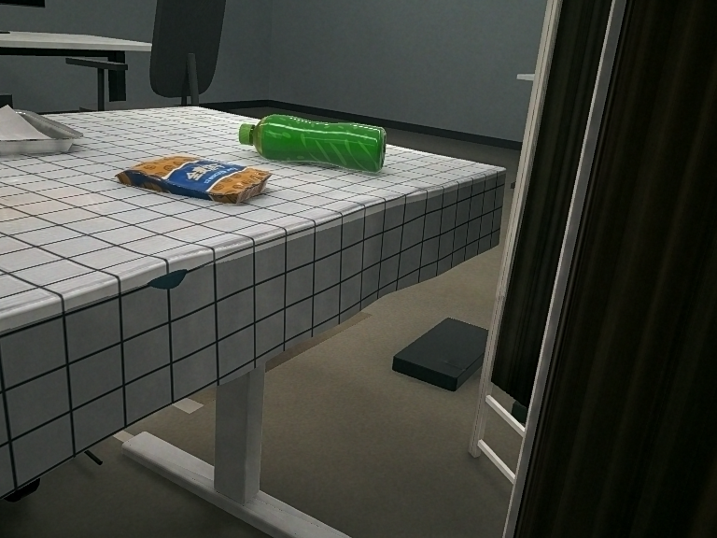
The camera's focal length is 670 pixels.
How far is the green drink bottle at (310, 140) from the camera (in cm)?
96.6
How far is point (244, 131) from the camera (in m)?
0.967
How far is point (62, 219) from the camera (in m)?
0.615
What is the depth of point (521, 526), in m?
0.598
